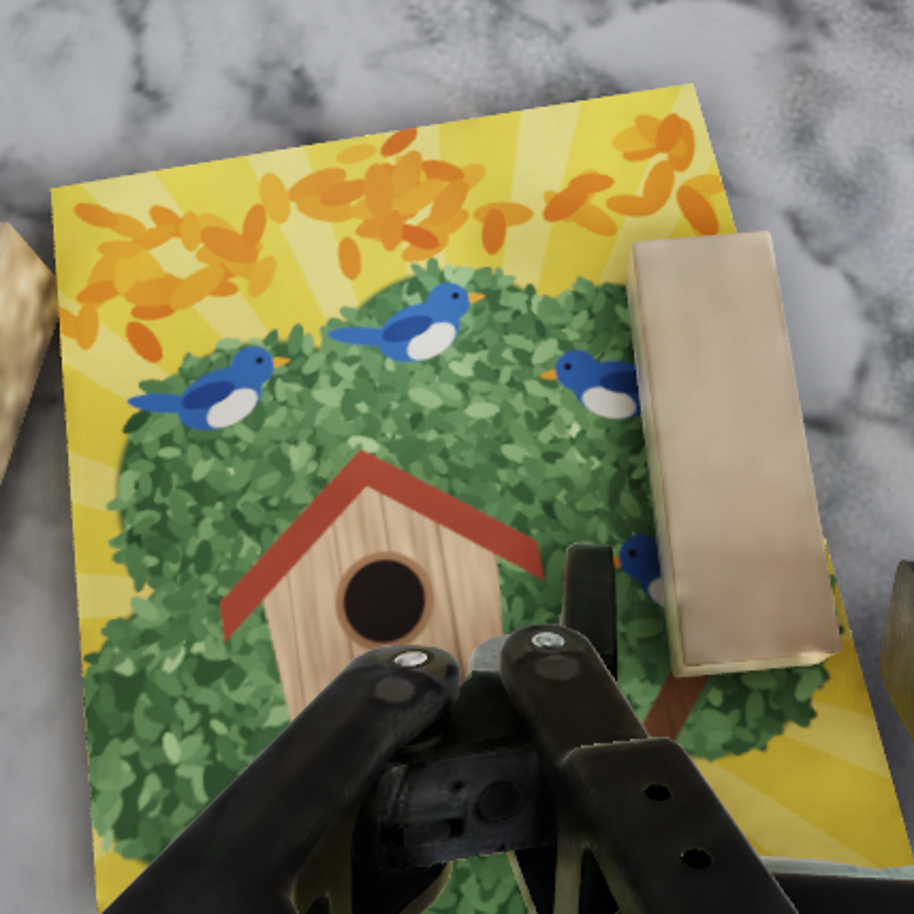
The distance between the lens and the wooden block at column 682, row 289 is 178 mm.
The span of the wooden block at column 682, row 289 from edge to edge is 27 mm.
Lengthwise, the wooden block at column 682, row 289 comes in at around 76 mm.
